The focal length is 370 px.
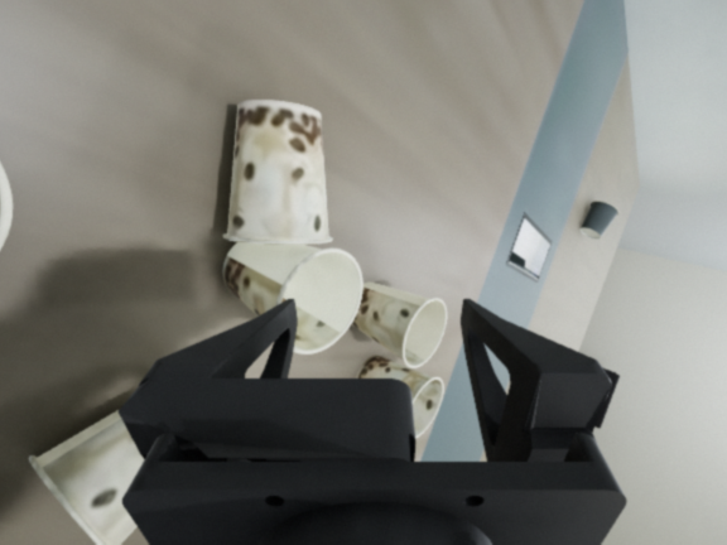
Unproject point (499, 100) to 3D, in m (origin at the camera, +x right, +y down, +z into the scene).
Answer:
(0.200, -0.253, 0.537)

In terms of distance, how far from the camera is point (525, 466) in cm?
7.5

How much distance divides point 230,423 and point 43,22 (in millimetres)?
230

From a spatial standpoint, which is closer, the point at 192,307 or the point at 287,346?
the point at 287,346

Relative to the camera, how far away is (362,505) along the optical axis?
7.5cm

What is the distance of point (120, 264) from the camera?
250 millimetres

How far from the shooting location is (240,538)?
0.277ft

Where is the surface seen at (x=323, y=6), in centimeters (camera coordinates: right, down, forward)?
(-3.0, -21.1, 29.9)

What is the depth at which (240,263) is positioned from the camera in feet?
0.93

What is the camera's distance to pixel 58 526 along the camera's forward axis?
27.0cm

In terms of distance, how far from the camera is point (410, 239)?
0.48 m

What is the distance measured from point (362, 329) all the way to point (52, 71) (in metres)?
0.32

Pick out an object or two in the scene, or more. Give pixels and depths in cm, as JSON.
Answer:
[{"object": "cream paper cup", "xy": [280, 129], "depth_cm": 24.2}, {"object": "silver rectangle", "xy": [537, 245], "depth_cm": 84.8}, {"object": "dark paper cup", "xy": [597, 227], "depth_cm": 105.5}]

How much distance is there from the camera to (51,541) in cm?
27.0

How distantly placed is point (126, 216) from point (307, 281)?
0.14 meters

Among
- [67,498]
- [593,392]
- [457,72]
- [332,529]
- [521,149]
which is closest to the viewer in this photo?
[332,529]

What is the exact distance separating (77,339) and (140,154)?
0.12 metres

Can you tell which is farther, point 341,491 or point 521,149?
point 521,149
